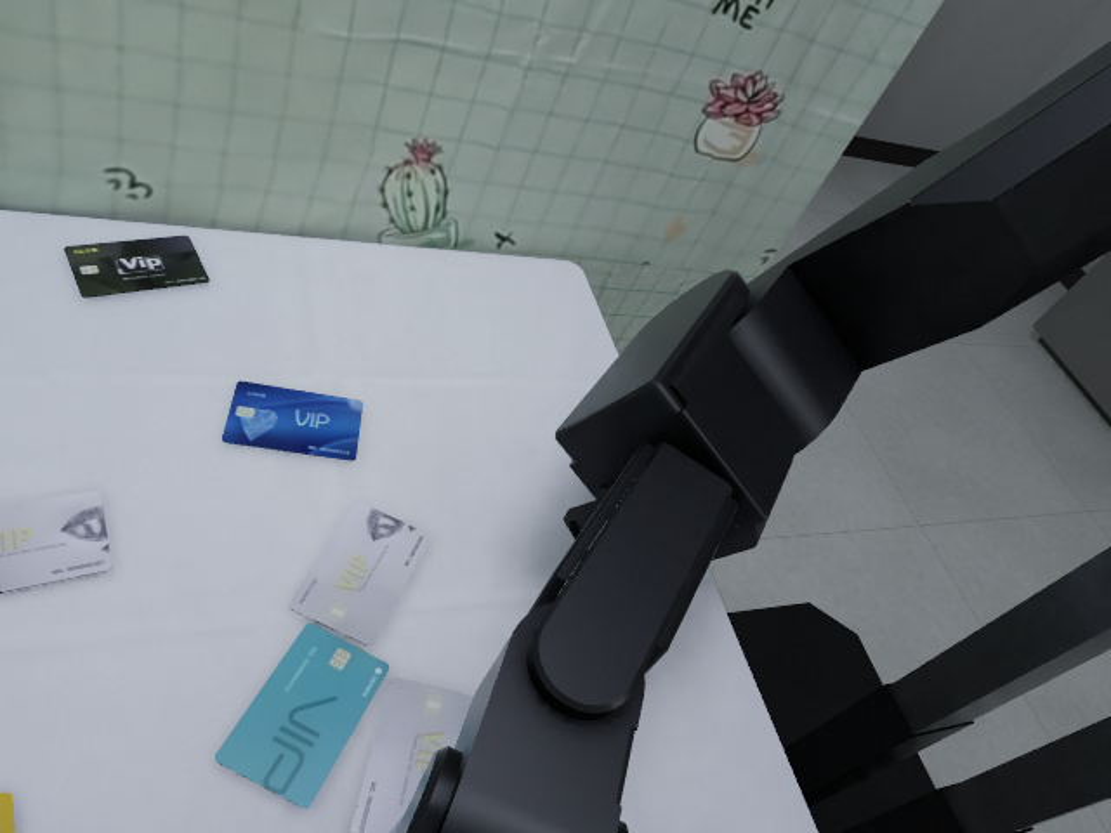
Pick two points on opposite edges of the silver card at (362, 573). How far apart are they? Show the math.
True size ≈ 5.4 cm
Endpoints: (323, 552), (400, 594)
Apparent size = sqrt((400 - 323)^2 + (594 - 552)^2) = 88 px
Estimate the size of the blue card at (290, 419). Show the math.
True size ≈ 8.6 cm
Endpoints: (229, 411), (359, 429)
Apparent size = sqrt((359 - 229)^2 + (429 - 411)^2) = 131 px
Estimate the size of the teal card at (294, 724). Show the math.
True size ≈ 8.5 cm
Endpoints: (260, 784), (343, 640)
Apparent size = sqrt((343 - 260)^2 + (784 - 640)^2) = 166 px
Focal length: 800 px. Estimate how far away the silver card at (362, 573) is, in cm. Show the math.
Distance from the camera = focal length * true size / apparent size = 800 * 5.4 / 88 = 49.1 cm
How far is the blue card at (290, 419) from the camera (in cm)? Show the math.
Distance from the camera = focal length * true size / apparent size = 800 * 8.6 / 131 = 52.5 cm
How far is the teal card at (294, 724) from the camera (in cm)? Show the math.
Distance from the camera = focal length * true size / apparent size = 800 * 8.5 / 166 = 41.0 cm
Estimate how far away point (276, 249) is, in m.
0.653
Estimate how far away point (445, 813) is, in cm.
26.9
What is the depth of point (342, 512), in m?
0.516
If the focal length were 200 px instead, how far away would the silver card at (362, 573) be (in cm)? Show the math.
Distance from the camera = focal length * true size / apparent size = 200 * 5.4 / 88 = 12.3 cm
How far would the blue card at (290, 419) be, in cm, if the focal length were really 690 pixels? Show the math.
Distance from the camera = focal length * true size / apparent size = 690 * 8.6 / 131 = 45.3 cm
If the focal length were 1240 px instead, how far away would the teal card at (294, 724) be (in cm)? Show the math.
Distance from the camera = focal length * true size / apparent size = 1240 * 8.5 / 166 = 63.5 cm
